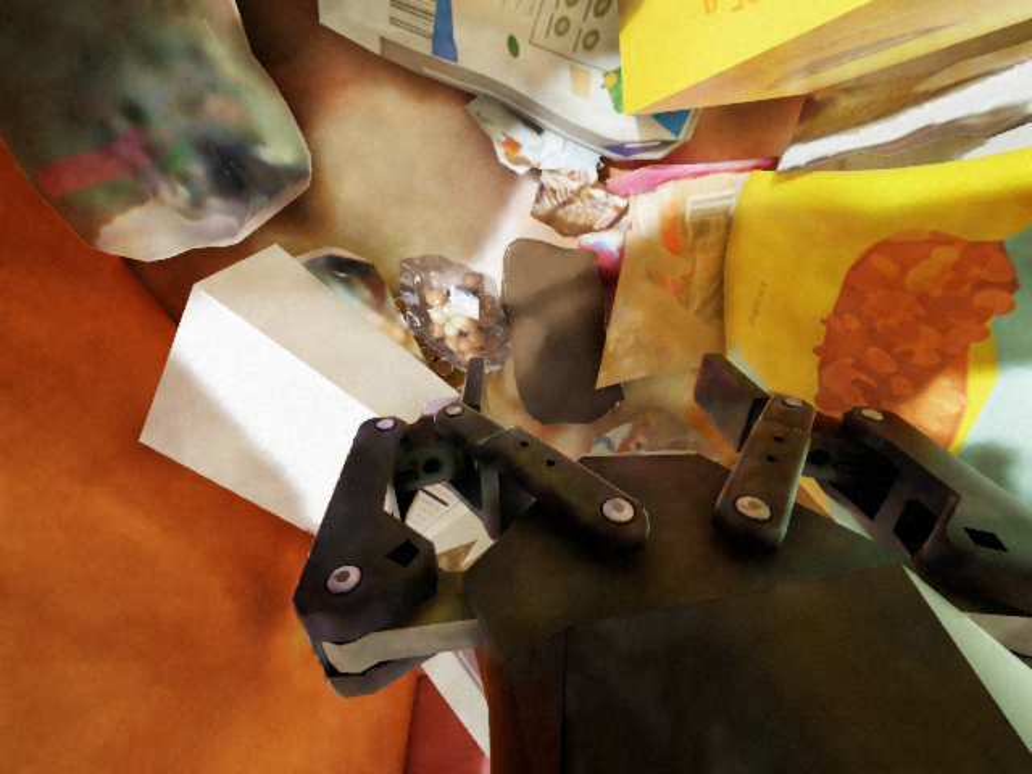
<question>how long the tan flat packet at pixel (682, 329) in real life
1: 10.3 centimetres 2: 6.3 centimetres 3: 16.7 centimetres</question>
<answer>1</answer>
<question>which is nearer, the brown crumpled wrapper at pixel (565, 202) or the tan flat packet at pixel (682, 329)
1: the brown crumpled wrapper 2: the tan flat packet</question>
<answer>1</answer>
